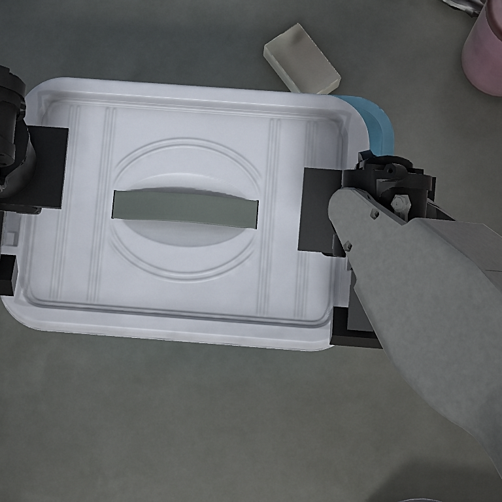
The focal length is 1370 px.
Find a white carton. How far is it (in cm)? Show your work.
Location: (297, 64)
Edges: (282, 81), (320, 51)
Size in the image = sqrt((320 - 282)**2 + (81 - 51)**2) = 48 px
Actual size ~ 5.0 cm
Distance from the camera = focal length * actual size / size in the image = 1370 * 5.0 / 48 = 142.7 cm
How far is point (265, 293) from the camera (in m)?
1.16
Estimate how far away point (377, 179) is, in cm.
91.2
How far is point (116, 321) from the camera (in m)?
1.15
